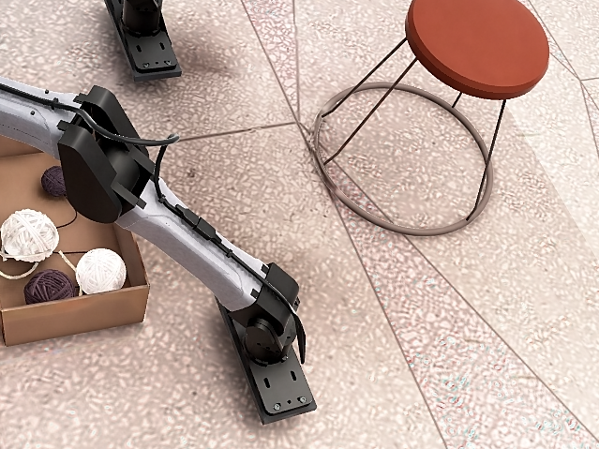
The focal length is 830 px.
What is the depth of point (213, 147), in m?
1.394
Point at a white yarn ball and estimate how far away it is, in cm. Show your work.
Location: (36, 228)
Edge pixels: (8, 218), (47, 256)
Size in the image = sqrt((47 - 8)**2 + (256 - 218)**2) = 54 px
Actual size ~ 7.5 cm
Depth = focal length * actual size / size in the image = 830 * 7.5 / 54 = 115.3 cm
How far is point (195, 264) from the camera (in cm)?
101.6
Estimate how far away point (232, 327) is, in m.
1.185
